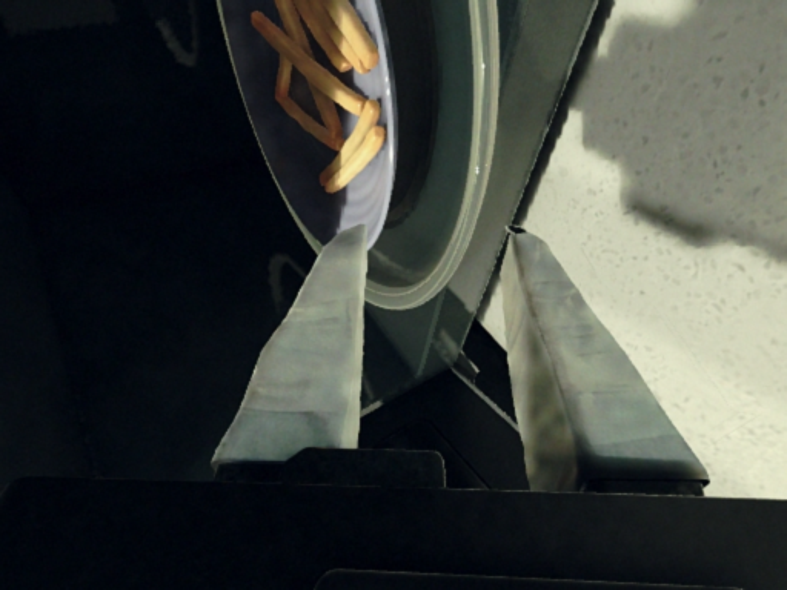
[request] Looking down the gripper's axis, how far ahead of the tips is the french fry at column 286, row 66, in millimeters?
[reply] Roughly 183 mm.
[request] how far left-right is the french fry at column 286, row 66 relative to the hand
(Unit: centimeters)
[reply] 8 cm to the left, more or less.
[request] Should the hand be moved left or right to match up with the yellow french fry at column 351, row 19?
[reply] I'd say left.
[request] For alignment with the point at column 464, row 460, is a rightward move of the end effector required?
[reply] yes
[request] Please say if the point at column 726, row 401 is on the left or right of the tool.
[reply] Pretty sure it's right.
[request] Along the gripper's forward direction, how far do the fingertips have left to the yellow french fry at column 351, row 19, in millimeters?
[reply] Approximately 116 mm.
